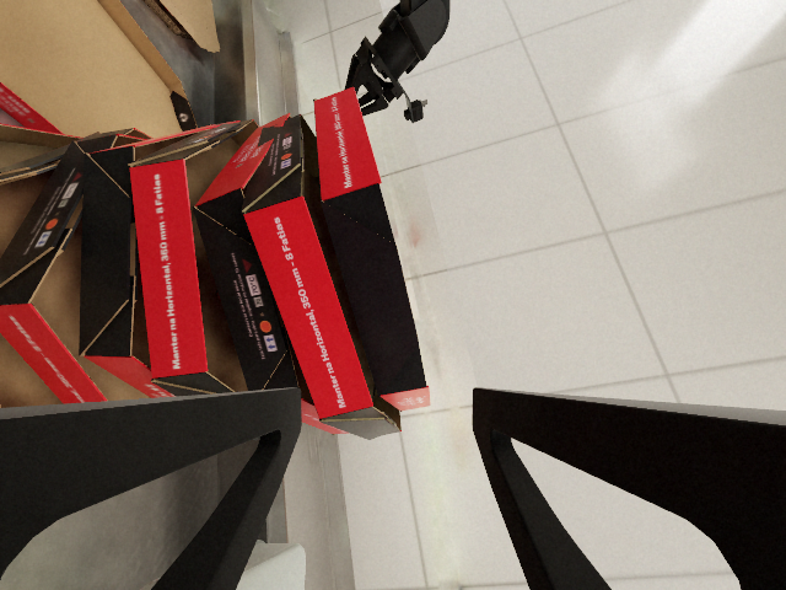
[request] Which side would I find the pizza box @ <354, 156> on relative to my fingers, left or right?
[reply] The pizza box @ <354, 156>? left.
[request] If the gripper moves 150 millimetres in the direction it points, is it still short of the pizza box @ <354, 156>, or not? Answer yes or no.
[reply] No.
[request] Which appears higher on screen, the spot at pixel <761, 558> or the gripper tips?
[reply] The gripper tips are higher in the photo.
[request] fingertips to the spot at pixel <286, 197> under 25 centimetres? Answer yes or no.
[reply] Yes.
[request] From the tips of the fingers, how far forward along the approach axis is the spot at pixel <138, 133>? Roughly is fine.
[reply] 0.19 metres or so.
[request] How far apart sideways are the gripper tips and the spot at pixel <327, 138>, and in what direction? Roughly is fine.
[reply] Approximately 0.05 metres left.
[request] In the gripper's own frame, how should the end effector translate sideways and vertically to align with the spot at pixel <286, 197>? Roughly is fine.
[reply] Move the gripper 0.06 metres left and 0.09 metres up.
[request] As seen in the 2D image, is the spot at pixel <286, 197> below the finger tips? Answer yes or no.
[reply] No.
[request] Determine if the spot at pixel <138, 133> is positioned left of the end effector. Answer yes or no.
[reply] Yes.
